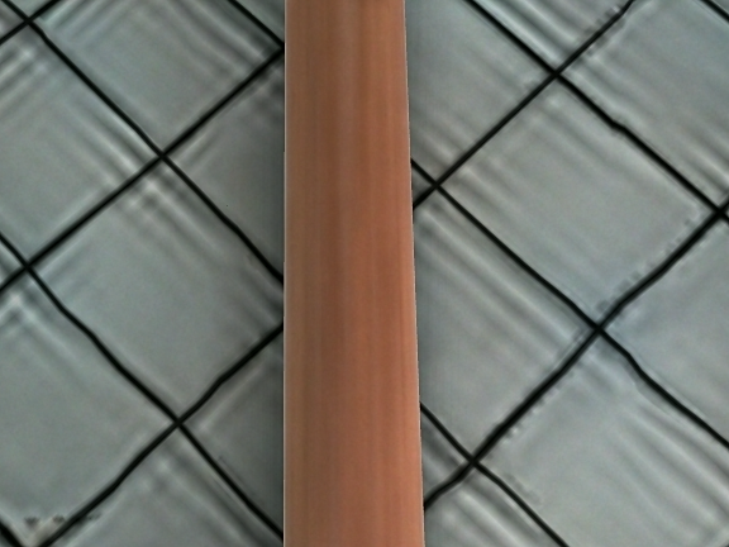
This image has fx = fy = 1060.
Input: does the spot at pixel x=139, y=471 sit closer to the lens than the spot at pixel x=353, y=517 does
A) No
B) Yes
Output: A) No
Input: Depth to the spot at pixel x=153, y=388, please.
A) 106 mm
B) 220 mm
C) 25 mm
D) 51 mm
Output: B) 220 mm
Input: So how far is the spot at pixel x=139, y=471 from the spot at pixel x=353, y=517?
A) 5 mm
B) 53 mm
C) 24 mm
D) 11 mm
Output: B) 53 mm
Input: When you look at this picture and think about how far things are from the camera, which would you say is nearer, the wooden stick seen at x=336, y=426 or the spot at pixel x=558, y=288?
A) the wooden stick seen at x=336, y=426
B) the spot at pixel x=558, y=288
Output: A) the wooden stick seen at x=336, y=426
